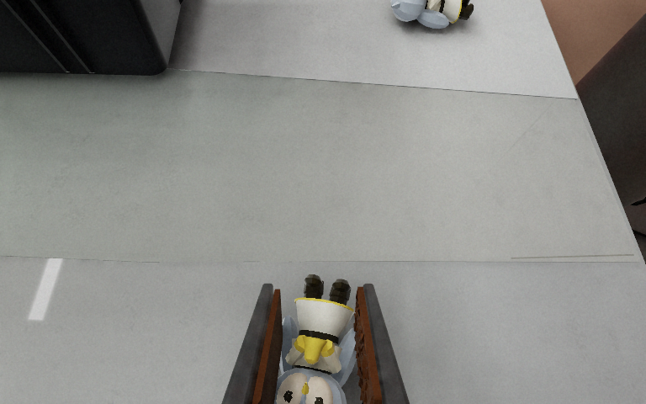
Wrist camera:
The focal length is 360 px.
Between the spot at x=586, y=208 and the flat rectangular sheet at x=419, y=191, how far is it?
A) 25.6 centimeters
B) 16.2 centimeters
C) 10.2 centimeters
C
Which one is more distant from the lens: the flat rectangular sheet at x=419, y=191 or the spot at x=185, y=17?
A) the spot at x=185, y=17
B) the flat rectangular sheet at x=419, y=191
A
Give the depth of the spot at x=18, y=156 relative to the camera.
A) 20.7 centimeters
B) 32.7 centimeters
A
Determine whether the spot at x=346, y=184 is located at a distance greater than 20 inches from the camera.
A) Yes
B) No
B
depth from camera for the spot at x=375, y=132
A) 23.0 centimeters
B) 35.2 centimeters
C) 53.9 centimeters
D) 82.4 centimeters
A
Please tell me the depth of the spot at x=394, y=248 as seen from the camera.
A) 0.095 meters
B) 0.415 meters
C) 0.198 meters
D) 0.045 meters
C
